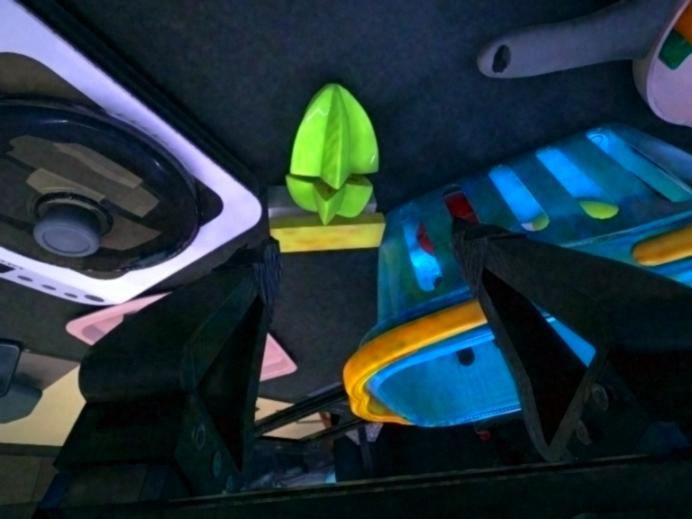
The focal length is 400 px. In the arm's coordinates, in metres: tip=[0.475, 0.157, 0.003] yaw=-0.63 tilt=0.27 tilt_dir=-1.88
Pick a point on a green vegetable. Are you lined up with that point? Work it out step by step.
Green vegetable: pixel (340, 141)
Going straight down, the gripper lands at: (334, 112)
Error right in the image ~ 0.001 m
Error up in the image ~ -0.009 m
Image right, in the arm's axes = (cos(yaw), sin(yaw)) = (cos(-0.63), sin(-0.63)) = (0.808, -0.589)
Image up, in the arm's axes = (-sin(yaw), cos(yaw)) = (0.589, 0.808)
Move = error right * image right + error up * image up = 0.001 * (0.808, -0.589) + (-0.009) * (0.589, 0.808) = (-0.004, -0.008) m
Target = tip + move = (0.475, 0.157) + (-0.004, -0.008) = (0.471, 0.149) m
Distance to move = sqrt((-0.004)**2 + (-0.008)**2) = 0.009 m
Lined up (within 0.02 m)? 0.009 < 0.02, so yes
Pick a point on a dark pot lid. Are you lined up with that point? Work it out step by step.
Dark pot lid: pixel (60, 195)
Going straight down, the gripper lands at: (334, 112)
Error right in the image ~ -0.132 m
Error up in the image ~ -0.009 m
Image right, in the arm's axes = (cos(yaw), sin(yaw)) = (cos(-0.63), sin(-0.63)) = (0.808, -0.589)
Image up, in the arm's axes = (-sin(yaw), cos(yaw)) = (0.589, 0.808)
Move = error right * image right + error up * image up = -0.132 * (0.808, -0.589) + (-0.009) * (0.589, 0.808) = (-0.112, 0.070) m
Target = tip + move = (0.475, 0.157) + (-0.112, 0.070) = (0.363, 0.227) m
Distance to move = sqrt((-0.112)**2 + 0.070**2) = 0.132 m
Lined up (within 0.02 m)? 0.132 >= 0.02, so no
